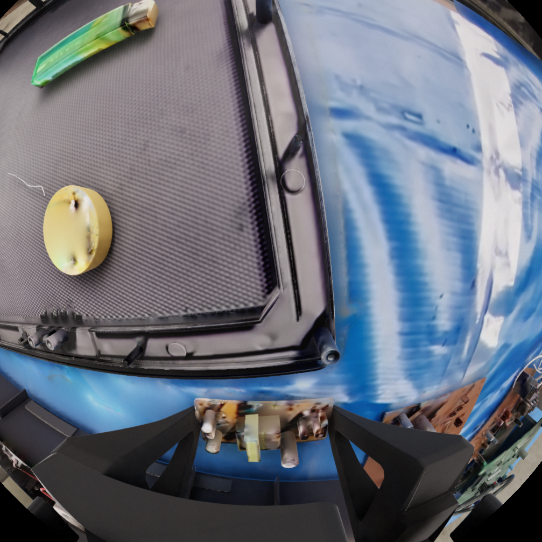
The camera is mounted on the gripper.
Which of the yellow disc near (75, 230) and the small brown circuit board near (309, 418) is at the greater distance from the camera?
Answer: The small brown circuit board
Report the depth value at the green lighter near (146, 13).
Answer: About 5.3 cm
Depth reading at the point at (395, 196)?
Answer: About 9.2 cm
